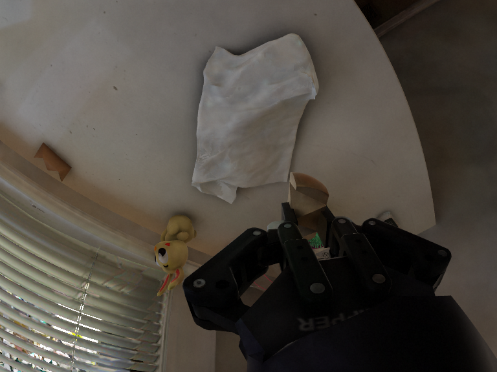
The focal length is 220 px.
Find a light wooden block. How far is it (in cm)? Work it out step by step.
Pixel: (299, 198)
Opposite edges: (289, 204), (325, 208)
Size in pixels = sqrt((325 - 289)^2 + (208 - 204)^2) = 36 px
Physical size ≈ 2.6 cm
Depth = focal length * physical size / size in pixels = 220 * 2.6 / 36 = 15.9 cm
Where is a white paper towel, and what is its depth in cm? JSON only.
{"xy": [259, 108], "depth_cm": 17.6}
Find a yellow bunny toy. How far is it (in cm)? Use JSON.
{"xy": [171, 242], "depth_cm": 30.4}
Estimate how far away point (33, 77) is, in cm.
15.3
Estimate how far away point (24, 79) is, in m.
0.150
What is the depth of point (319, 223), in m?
0.152
